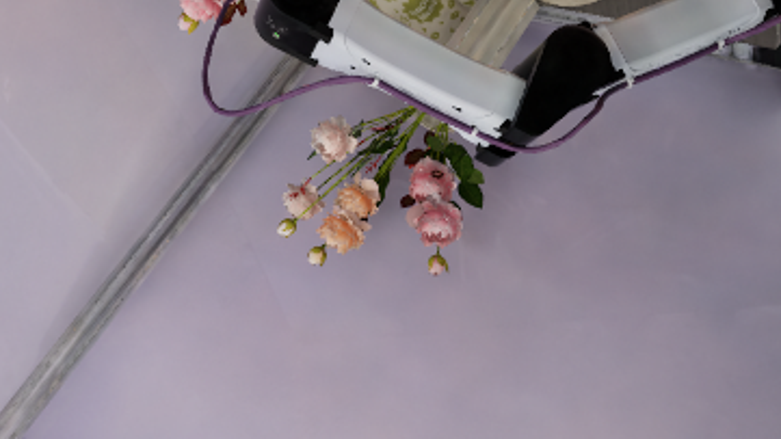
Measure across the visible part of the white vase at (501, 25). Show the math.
Physical span ~ 7.7 cm
Opposite edges: (473, 6), (519, 37)
Apparent span = sqrt((519 - 473)**2 + (37 - 6)**2) = 55 px
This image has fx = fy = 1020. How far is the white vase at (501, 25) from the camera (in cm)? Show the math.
Depth = focal length * physical span / apparent span = 1020 * 7.7 / 55 = 142.8 cm
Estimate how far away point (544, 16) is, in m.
1.488
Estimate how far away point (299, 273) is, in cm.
142.2
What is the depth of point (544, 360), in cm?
120.1
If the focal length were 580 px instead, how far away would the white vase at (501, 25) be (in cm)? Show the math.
Depth = focal length * physical span / apparent span = 580 * 7.7 / 55 = 81.2 cm
